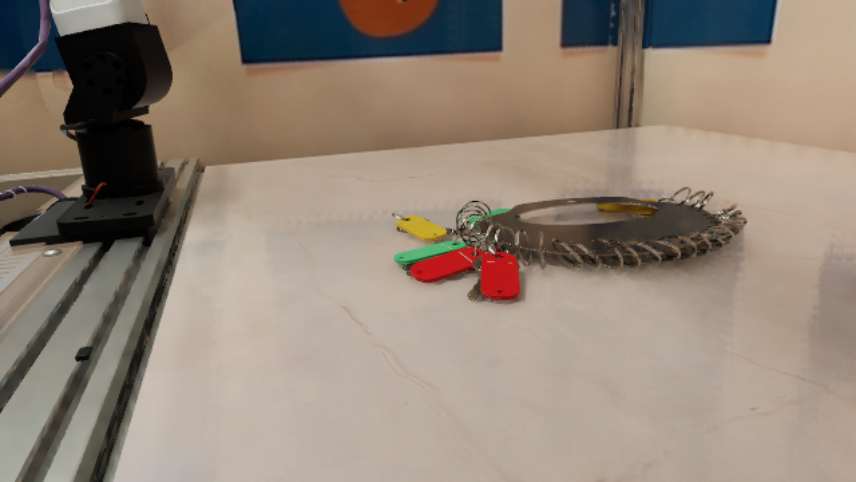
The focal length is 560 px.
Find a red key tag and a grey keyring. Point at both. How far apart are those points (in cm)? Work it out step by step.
Red key tag: pixel (492, 285), depth ≈ 31.4 cm
Grey keyring: pixel (631, 233), depth ≈ 37.6 cm
Offset in the image plane ≈ 10.5 cm
Depth offset = 37.6 - 31.4 = 6.2 cm
Distance = √(offset in the image plane² + depth offset²) = √(10.5² + 6.2²) = 12.2 cm
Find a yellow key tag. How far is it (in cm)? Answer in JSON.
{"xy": [432, 229], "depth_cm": 42.1}
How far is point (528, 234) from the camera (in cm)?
38.4
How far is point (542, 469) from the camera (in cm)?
18.5
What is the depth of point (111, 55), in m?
0.460
